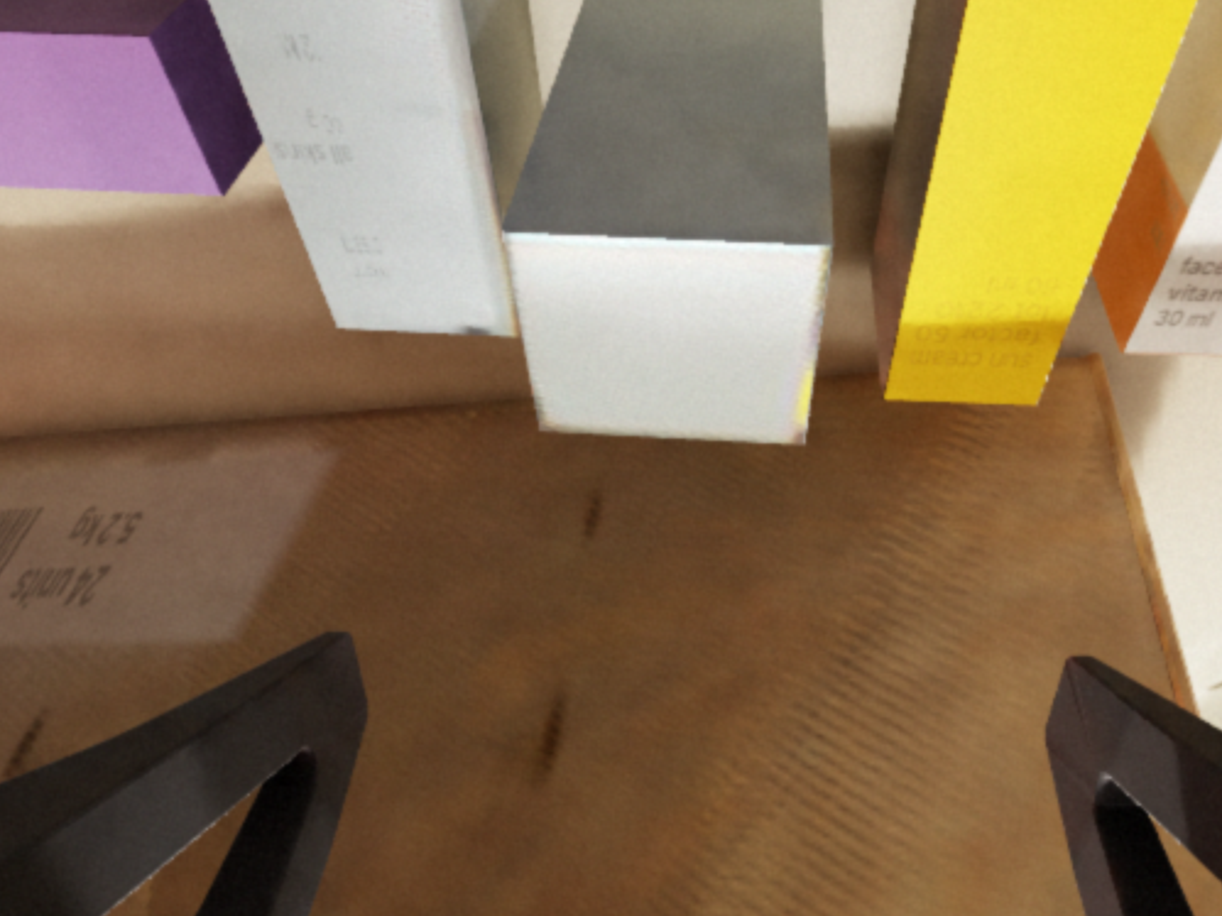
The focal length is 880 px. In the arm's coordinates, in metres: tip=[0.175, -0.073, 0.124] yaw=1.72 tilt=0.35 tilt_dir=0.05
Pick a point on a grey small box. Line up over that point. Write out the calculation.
Grey small box: at (684, 172)
Where the gripper would land: (728, 343)
Gap right in the picture ≈ -0.009 m
Gap up in the picture ≈ 0.021 m
Picture right, in the arm's axes = (cos(yaw), sin(yaw)) = (cos(1.72), sin(1.72)) = (-0.149, 0.989)
Picture up, in the arm's axes = (-sin(yaw), cos(yaw)) = (-0.989, -0.149)
Move = gap right × picture right + gap up × picture up = -0.009 × (-0.149, 0.989) + 0.021 × (-0.989, -0.149) = (-0.019, -0.012) m
Goal = tip + move = (0.175, -0.073) + (-0.019, -0.012) = (0.156, -0.085) m
Distance to move = √((-0.019)² + (-0.012)²) = 0.022 m
Lined up before the move (within 0.02 m)? 0.022 ≥ 0.02, so no
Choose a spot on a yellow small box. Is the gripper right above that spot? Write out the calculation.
Yellow small box: at (1022, 33)
Where the gripper would land: (728, 343)
Gap right in the picture ≈ 0.051 m
Gap up in the picture ≈ 0.031 m
Picture right, in the arm's axes = (cos(yaw), sin(yaw)) = (cos(1.72), sin(1.72)) = (-0.149, 0.989)
Picture up, in the arm's axes = (-sin(yaw), cos(yaw)) = (-0.989, -0.149)
Move = gap right × picture right + gap up × picture up = 0.051 × (-0.149, 0.989) + 0.031 × (-0.989, -0.149) = (-0.038, 0.046) m
Goal = tip + move = (0.175, -0.073) + (-0.038, 0.046) = (0.137, -0.027) m
Distance to move = √((-0.038)² + 0.046²) = 0.060 m
Lined up (within 0.02 m)? 0.060 ≥ 0.02, so no
